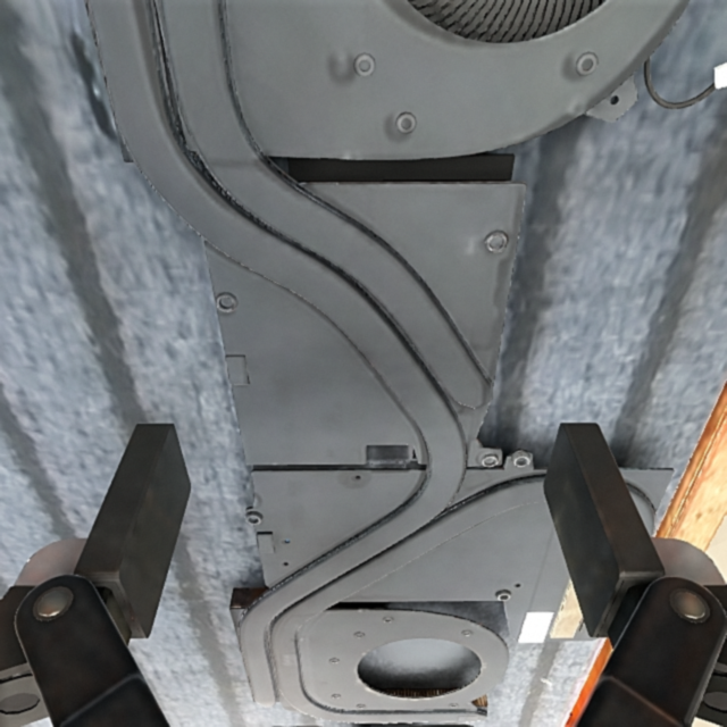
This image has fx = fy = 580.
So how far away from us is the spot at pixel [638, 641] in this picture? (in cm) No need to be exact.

Approximately 9 centimetres.

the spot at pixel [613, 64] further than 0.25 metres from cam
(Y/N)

N.

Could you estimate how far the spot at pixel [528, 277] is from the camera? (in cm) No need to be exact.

Approximately 14 centimetres.

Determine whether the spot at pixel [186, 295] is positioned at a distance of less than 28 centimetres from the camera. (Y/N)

Y.

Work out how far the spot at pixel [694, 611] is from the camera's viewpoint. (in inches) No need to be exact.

Approximately 4 inches.

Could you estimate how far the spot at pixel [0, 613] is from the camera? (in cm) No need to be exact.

Approximately 10 centimetres.

